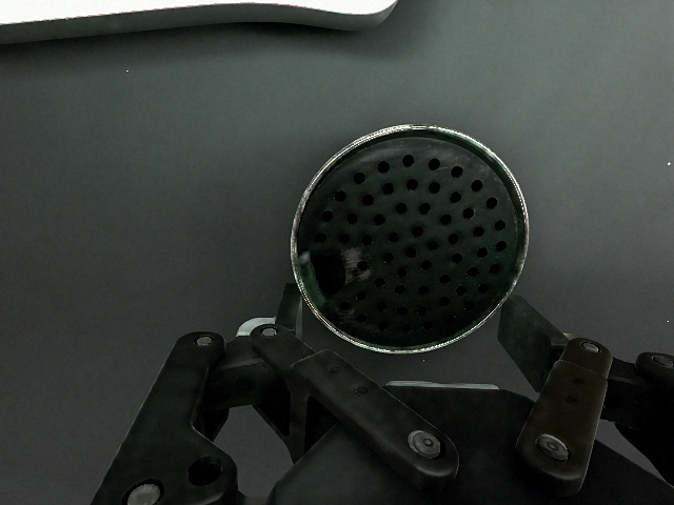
**From where the camera is, is the round perforated disc at (456, 305) the more distant one compared to the spot at (210, 245)?
[a] Yes [b] No**
[b] No

**whats closer to the camera the spot at (586, 6) or the shallow round dish at (348, 152)
[a] the shallow round dish at (348, 152) [b] the spot at (586, 6)**
[a] the shallow round dish at (348, 152)

**distance from camera to the spot at (517, 15)?
[a] 76 mm [b] 20 mm [c] 39 mm [d] 147 mm**
[d] 147 mm

**Camera distance of the spot at (137, 64)?
[a] 286 mm [b] 76 mm [c] 147 mm [d] 554 mm**
[c] 147 mm

**Work out how far the shallow round dish at (348, 152) is from the round perforated disc at (456, 305).
[a] 52 mm [b] 74 mm**
[b] 74 mm

